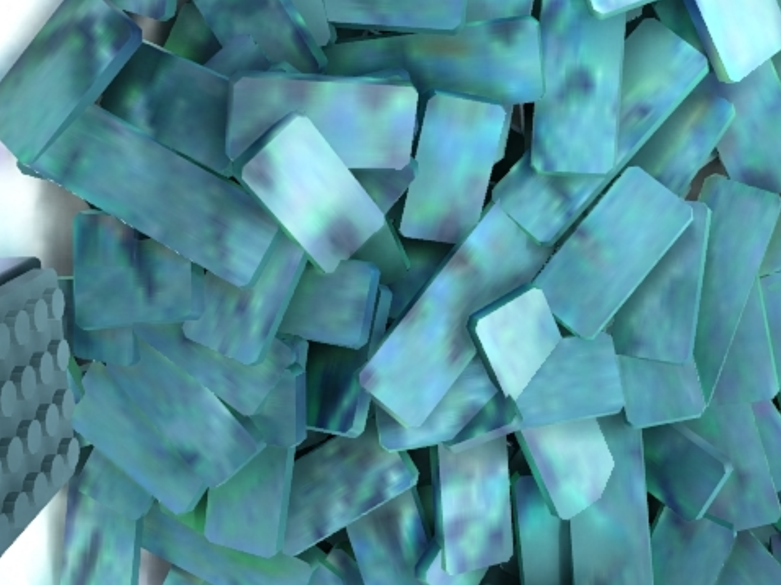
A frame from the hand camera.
In end-effector terms, how much left/right and up/down until the tool tip points at the teal rectangular block at <265, 10>? (Unit: cm)
left: 2.7 cm, then up: 3.6 cm
gap between jaw tips and the spot at <92, 455>? (Unit: cm)
about 7.1 cm
Tell me how the hand must move, in its own frame, to be at the spot at <670, 440>. (Unit: cm)
right: 3.1 cm, then down: 2.6 cm, then forward: 3.2 cm
From the tips of the fingers, how far is it to the spot at <15, 133>? (Unit: cm)
about 6.8 cm
Does the TCP fall short of the teal rectangular block at <265, 10> after 1.6 cm along its heading? (yes/no)
yes
